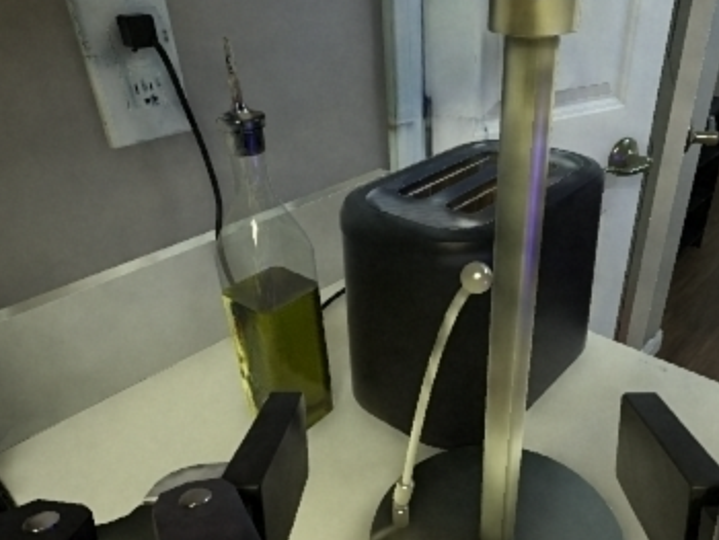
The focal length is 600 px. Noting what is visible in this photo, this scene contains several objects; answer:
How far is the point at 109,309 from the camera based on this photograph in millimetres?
551

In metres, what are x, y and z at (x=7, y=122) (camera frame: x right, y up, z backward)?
(-0.259, 0.109, -0.490)

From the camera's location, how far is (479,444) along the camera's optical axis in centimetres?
46.5

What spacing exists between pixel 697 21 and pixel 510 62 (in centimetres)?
90.4

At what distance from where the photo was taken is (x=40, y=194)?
20.48 inches

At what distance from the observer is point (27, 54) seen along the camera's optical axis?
48.7 cm

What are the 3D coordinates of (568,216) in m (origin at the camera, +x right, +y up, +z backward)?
(0.164, 0.040, -0.448)

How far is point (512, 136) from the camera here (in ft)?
0.808

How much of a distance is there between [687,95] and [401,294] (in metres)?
0.829

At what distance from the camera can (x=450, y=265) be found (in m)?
0.392

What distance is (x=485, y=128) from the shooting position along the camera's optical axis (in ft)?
2.789

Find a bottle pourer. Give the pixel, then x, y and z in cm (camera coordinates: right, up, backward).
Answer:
(237, 140), at (-7.5, 8.2, -40.4)

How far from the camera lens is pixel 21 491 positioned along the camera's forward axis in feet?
1.587

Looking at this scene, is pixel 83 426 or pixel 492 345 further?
pixel 83 426

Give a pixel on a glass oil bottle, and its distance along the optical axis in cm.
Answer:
(270, 309), 43.8 cm

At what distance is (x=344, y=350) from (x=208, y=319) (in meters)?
0.140

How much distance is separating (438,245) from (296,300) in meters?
0.123
